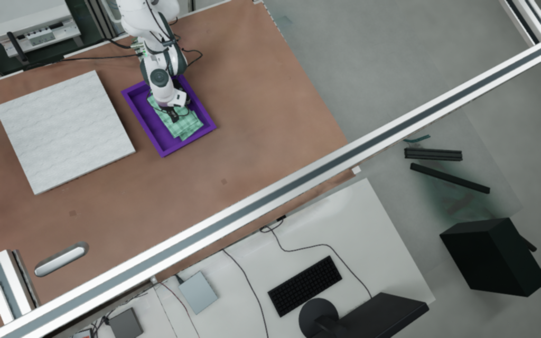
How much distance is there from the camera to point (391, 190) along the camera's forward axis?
2.73 meters

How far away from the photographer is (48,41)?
218.0 centimetres

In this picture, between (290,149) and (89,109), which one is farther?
(290,149)

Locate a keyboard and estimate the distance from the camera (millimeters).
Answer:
[305,282], 1707 millimeters

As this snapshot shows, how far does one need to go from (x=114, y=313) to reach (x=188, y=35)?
142.7cm

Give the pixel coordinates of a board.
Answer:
(52, 116)

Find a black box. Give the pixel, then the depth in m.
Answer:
(122, 328), 1.507 m

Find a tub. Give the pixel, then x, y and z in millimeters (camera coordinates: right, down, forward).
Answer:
[164, 145], at (-526, -116, 1737)

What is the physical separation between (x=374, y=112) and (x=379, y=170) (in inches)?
19.04

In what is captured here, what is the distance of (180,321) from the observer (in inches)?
62.40

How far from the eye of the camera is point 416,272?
72.29 inches

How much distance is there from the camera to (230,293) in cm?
164.9

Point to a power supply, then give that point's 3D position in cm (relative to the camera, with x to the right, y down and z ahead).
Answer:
(196, 292), at (-33.0, 55.5, 157.7)

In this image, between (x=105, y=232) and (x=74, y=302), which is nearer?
(x=74, y=302)

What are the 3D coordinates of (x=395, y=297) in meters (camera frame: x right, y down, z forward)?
(0.530, 0.546, 1.493)

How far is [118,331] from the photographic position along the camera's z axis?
150.1cm

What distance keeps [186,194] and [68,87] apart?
0.73 meters

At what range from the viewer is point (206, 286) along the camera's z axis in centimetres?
159.1

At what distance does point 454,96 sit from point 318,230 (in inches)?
46.46

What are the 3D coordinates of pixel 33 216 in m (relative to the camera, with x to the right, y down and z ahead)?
(-1.055, 0.211, 1.567)

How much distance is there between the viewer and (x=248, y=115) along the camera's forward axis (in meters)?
1.86

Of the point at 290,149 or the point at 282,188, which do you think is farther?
the point at 290,149
